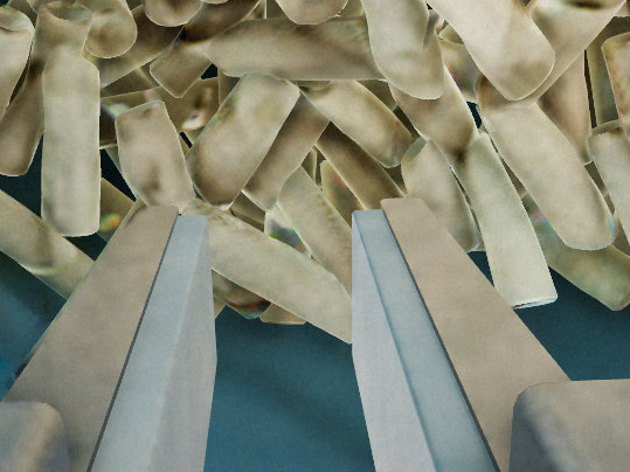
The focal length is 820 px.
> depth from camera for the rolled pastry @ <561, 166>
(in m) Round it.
0.16 m
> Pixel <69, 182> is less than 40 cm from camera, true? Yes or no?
Yes
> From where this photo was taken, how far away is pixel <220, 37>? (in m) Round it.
0.16 m
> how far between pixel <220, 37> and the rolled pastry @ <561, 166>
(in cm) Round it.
7 cm
